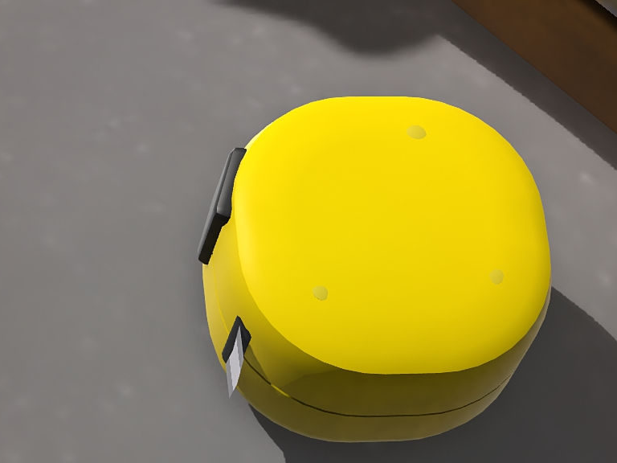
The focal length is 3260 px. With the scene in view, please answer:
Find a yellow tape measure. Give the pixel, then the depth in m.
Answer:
(339, 283), 0.592 m

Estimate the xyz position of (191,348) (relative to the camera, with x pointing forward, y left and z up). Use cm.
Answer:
(62.9, 2.3, -2.3)

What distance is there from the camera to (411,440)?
63.1 cm

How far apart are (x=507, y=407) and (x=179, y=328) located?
6.6cm

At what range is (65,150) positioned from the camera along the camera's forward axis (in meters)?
0.653

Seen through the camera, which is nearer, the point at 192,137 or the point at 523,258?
the point at 523,258

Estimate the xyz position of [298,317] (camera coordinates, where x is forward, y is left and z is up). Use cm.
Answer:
(58.8, 0.2, -1.6)

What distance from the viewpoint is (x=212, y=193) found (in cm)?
64.7

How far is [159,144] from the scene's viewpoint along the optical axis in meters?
0.654

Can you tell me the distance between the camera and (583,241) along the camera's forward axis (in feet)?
2.153

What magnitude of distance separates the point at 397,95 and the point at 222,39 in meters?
0.038

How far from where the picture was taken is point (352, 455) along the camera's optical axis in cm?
62.6

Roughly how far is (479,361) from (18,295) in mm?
96

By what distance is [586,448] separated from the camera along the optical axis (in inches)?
25.37

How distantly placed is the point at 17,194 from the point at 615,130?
120mm

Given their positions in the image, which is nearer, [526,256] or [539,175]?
[526,256]

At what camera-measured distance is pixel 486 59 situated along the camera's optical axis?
66.9 centimetres
